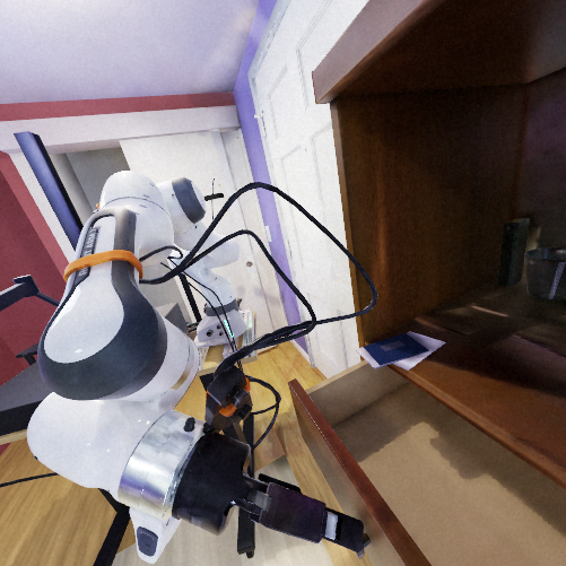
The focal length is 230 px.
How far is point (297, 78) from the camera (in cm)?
97.6
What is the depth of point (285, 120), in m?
1.197
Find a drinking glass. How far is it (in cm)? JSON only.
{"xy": [557, 267], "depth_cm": 37.0}
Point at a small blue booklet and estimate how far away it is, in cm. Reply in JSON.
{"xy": [406, 356], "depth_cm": 33.9}
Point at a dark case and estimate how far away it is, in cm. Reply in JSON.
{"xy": [519, 243], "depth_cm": 44.1}
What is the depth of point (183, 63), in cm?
131.7
